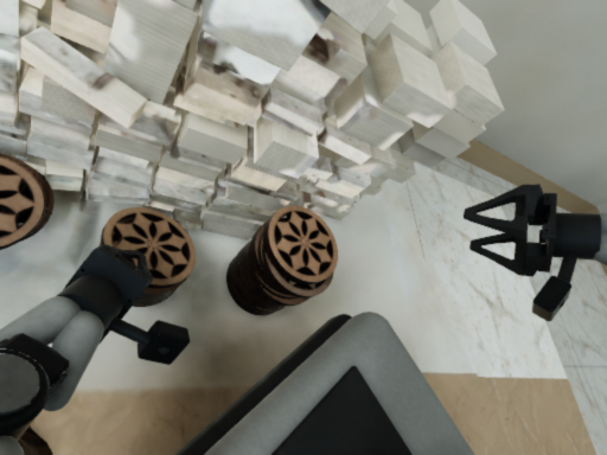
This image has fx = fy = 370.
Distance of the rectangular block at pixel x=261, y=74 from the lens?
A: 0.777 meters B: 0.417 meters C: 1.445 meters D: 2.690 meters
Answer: B: 0.417 meters
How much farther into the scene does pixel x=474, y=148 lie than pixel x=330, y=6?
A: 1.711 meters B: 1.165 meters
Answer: B: 1.165 meters
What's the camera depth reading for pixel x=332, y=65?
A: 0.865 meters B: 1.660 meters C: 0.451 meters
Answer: C: 0.451 meters
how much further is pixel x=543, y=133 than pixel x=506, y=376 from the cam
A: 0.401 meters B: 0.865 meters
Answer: A: 0.401 meters
